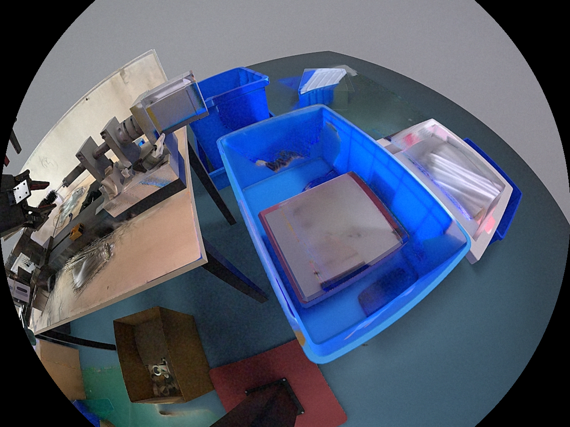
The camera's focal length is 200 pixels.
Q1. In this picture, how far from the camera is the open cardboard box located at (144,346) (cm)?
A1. 61.2 centimeters.

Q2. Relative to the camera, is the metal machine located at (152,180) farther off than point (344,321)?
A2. No

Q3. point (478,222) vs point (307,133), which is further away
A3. My answer is point (307,133).

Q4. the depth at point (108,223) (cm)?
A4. It's roughly 30.0 centimeters from the lens.

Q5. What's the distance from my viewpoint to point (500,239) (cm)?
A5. It's roughly 53.1 centimeters from the lens.

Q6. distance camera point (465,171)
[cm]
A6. Close to 49.8 centimeters.

